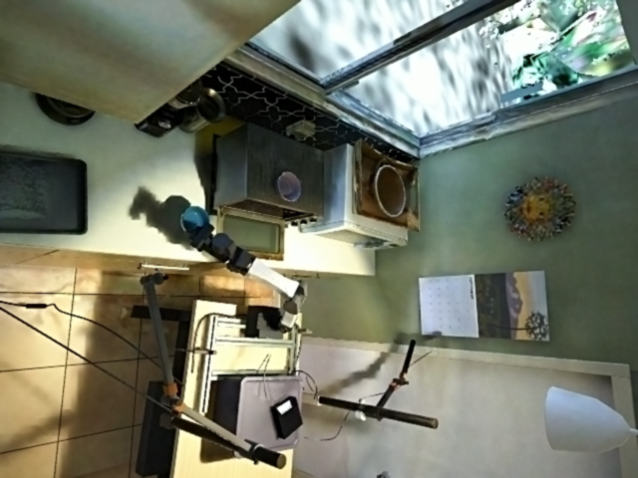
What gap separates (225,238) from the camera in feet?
4.360

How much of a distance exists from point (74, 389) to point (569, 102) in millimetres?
2735

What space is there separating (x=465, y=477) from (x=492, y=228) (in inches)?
47.27

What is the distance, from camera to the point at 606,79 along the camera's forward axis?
5.507 ft

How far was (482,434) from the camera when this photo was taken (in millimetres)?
1874

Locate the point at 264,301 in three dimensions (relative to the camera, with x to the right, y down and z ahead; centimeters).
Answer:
(-40.0, 45.9, 294.5)

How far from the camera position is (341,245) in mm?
2208

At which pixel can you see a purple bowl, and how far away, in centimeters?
(286,191), 159.3 centimeters

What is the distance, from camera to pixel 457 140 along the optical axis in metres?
2.129

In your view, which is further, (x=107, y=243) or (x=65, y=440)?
(x=65, y=440)

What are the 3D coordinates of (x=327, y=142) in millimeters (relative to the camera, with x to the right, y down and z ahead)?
(43, -493, 2046)

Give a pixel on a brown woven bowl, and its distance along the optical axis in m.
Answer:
(389, 194), 2.020 m

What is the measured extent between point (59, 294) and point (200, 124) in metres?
1.226

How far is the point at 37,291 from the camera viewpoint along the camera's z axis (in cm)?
195.6

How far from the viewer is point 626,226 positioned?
62.13 inches

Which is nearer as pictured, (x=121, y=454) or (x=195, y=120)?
(x=195, y=120)

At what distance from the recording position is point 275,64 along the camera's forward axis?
4.880ft

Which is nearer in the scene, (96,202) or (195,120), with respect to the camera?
(96,202)

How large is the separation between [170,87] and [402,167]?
148.7 centimetres
